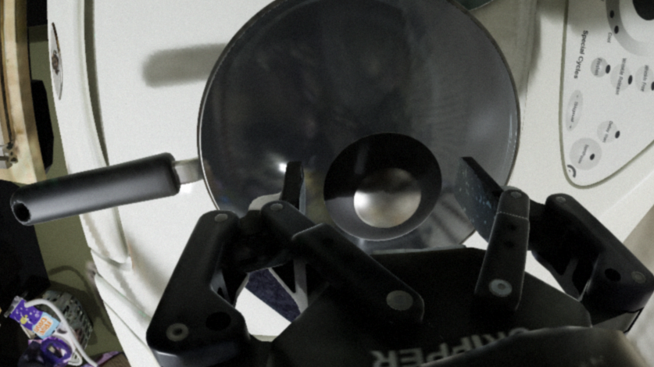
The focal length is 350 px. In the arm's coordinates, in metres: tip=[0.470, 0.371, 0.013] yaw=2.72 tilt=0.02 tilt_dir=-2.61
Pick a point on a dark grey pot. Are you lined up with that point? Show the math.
Dark grey pot: pixel (87, 187)
Going straight down, the gripper lands at: (377, 167)
Offset right in the image ≈ -0.176 m
Offset up in the image ≈ -0.016 m
Image right, in the arm's axes = (cos(yaw), sin(yaw)) = (cos(2.72), sin(2.72)) = (-0.912, 0.409)
Image up, in the arm's axes = (-sin(yaw), cos(yaw)) = (-0.409, -0.912)
Move = offset right × image right + offset up × image up = -0.176 × (-0.912, 0.409) + (-0.016) × (-0.409, -0.912) = (0.167, -0.057) m
Goal = tip + move = (0.470, 0.371) + (0.167, -0.057) = (0.637, 0.314) m
Distance to move = √(0.167² + (-0.057)²) = 0.176 m
Lined up (within 0.02 m)? 0.176 ≥ 0.02, so no
